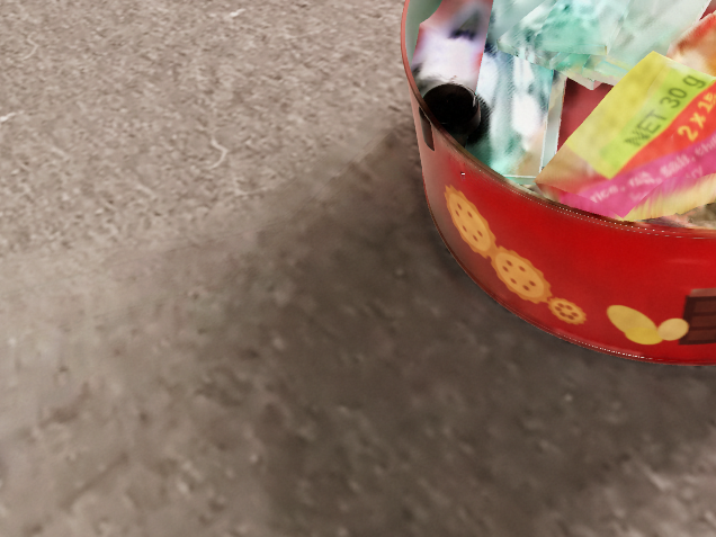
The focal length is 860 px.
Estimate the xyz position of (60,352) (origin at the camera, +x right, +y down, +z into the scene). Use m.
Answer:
(-0.139, 0.040, 0.406)

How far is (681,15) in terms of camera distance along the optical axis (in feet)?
1.139

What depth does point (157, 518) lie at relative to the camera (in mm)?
349

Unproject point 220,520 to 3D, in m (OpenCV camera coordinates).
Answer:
(-0.055, 0.100, 0.343)

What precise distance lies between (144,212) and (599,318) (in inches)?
9.47

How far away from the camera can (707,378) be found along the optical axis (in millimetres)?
337

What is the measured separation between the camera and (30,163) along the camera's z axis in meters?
0.486

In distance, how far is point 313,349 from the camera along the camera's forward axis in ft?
1.248

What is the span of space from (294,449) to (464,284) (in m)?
0.105

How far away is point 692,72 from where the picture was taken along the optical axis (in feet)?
0.851

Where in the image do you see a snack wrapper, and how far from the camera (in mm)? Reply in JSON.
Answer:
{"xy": [646, 163], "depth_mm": 267}

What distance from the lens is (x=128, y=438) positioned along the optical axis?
1.222 feet

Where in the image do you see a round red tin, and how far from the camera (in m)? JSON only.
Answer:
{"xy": [715, 283], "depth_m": 0.295}

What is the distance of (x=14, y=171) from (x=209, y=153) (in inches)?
4.51

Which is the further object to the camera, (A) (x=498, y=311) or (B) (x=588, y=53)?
(A) (x=498, y=311)

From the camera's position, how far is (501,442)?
33.9cm

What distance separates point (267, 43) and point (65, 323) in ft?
0.671

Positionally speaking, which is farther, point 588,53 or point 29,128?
point 29,128

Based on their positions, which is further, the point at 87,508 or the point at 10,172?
the point at 10,172
